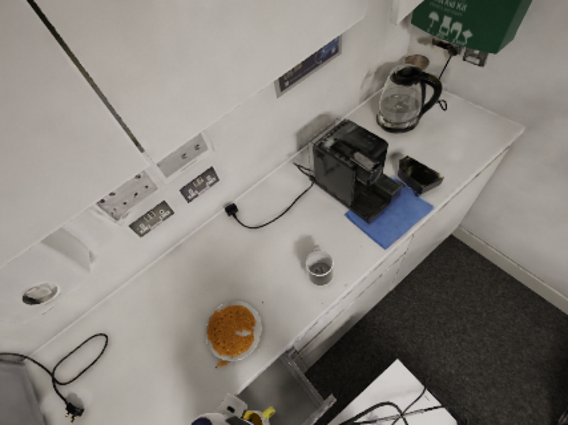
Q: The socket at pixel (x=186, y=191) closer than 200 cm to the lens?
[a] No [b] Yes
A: b
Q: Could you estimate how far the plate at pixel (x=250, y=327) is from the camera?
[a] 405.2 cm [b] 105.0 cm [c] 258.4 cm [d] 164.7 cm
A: b
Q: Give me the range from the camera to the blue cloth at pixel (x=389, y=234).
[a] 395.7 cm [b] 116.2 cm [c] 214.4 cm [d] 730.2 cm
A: b
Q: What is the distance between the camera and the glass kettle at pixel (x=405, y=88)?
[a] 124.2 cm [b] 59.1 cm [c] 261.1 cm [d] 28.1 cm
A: a
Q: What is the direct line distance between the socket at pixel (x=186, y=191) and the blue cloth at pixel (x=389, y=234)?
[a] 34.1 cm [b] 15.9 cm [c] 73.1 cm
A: c
